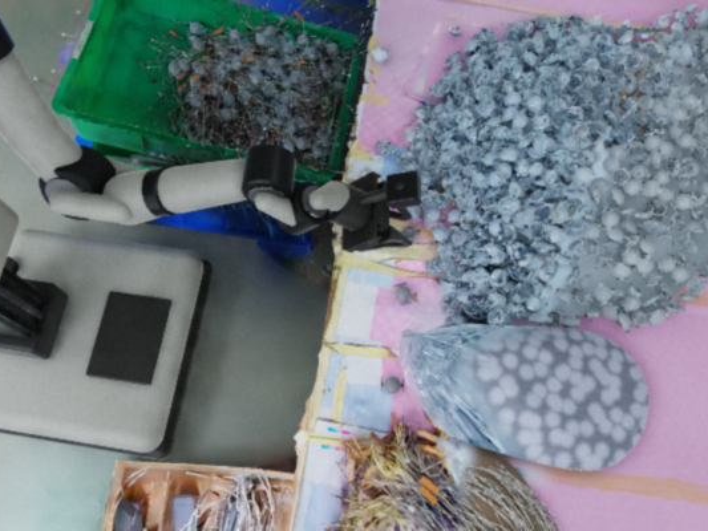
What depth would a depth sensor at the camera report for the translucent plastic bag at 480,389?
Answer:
It's 0.88 m away.
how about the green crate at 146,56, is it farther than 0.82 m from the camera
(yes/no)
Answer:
yes
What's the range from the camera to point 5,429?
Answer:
1.46 m, roughly.
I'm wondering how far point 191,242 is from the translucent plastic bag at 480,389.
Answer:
It comes to 1.11 m.
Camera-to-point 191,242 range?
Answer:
Looks like 1.79 m.
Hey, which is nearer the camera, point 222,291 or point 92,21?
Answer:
Point 92,21, by the look of it.
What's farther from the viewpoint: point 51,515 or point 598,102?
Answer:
That would be point 51,515.
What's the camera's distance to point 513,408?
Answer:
Roughly 0.87 m from the viewpoint.
